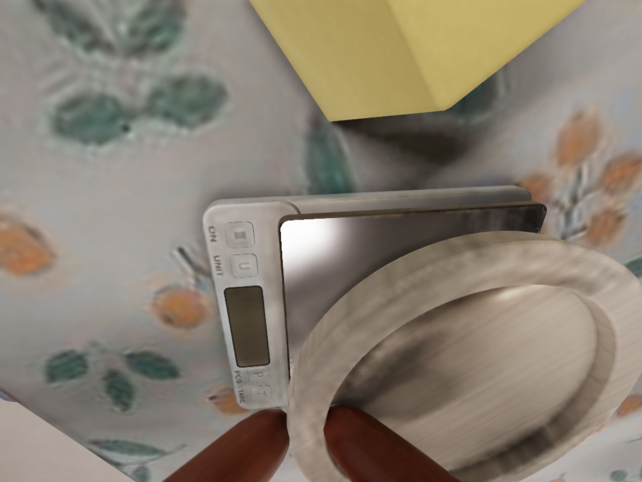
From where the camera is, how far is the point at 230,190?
0.095 m

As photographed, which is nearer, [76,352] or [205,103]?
[205,103]

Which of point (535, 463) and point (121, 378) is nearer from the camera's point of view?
point (535, 463)

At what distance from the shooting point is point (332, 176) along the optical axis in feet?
0.327

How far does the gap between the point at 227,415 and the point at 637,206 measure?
223mm

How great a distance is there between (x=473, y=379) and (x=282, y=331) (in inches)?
2.73

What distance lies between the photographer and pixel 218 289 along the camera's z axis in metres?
0.100

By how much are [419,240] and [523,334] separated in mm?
38

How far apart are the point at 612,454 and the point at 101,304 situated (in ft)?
1.219

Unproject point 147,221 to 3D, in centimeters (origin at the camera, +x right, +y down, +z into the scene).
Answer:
(-6.5, -0.7, 9.5)

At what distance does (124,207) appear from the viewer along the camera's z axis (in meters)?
0.091

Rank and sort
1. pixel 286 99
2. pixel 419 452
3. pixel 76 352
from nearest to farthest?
1. pixel 419 452
2. pixel 286 99
3. pixel 76 352

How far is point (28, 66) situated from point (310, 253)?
10.1cm

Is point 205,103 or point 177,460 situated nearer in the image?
point 205,103

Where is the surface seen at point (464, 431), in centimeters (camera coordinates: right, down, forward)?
(4.7, 6.2, 9.0)

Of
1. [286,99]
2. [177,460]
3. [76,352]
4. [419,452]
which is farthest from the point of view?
[177,460]

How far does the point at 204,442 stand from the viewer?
148 mm

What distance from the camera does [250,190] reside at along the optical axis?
9.6 cm

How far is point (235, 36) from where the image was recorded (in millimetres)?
78

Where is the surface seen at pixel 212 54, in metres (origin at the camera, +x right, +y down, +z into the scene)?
(-0.034, -0.057, 0.079)

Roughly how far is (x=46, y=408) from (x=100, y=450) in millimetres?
40

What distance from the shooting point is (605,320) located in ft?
0.238

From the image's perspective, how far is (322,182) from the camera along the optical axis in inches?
3.94
